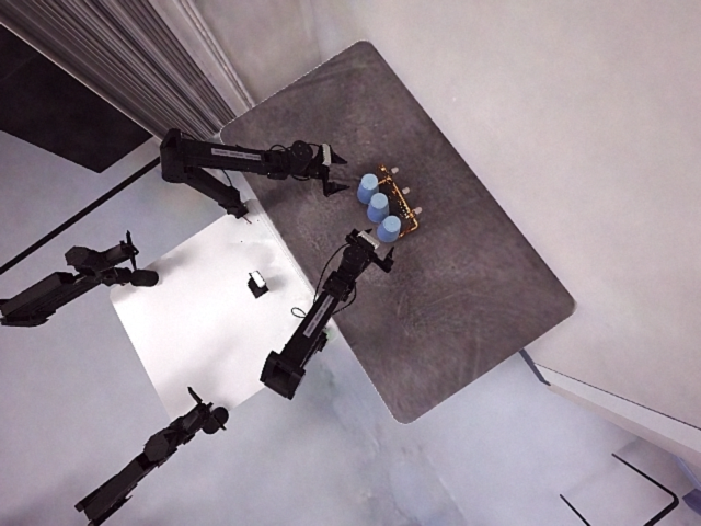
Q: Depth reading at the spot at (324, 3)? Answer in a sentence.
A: The spot at (324, 3) sits about 1.256 meters away.
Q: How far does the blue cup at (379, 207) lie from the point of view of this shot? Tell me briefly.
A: Looks like 0.859 meters.
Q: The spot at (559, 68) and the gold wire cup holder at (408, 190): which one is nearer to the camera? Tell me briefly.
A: the spot at (559, 68)
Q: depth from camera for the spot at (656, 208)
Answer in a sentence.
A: The depth is 0.542 meters.
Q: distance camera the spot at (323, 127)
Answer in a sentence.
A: I'd say 1.072 meters.
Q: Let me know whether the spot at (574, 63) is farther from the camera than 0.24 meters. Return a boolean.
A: True
